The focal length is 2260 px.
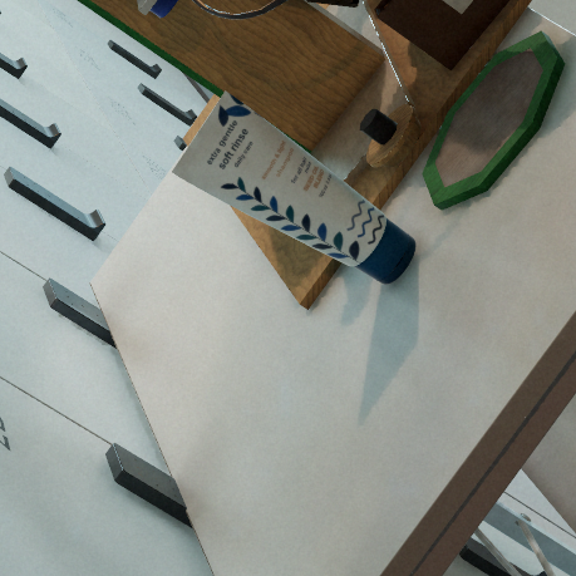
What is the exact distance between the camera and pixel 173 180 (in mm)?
1929

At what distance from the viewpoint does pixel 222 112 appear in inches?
54.06

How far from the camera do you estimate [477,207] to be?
1.370 meters

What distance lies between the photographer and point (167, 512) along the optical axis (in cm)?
149.4

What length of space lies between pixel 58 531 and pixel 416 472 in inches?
8.48

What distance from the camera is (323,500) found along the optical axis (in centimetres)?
132.6

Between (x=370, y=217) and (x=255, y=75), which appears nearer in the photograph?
(x=370, y=217)

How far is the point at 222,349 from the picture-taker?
1604mm

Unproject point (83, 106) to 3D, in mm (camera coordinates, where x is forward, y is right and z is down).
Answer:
(3123, -283, -252)

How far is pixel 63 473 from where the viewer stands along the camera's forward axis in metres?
1.419

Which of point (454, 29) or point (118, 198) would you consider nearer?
point (454, 29)

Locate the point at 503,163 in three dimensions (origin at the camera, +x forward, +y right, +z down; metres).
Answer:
(1.362, 0.130, -0.075)

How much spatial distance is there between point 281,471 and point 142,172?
5.044 feet

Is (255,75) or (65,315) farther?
(65,315)

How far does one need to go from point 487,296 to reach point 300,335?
0.232m

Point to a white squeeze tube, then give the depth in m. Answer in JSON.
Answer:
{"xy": [246, 156], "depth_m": 1.376}

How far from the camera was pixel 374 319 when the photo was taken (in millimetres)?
1408

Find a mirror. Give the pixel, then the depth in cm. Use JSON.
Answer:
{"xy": [467, 163], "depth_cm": 140.0}

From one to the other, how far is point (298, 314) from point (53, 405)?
18.2 cm
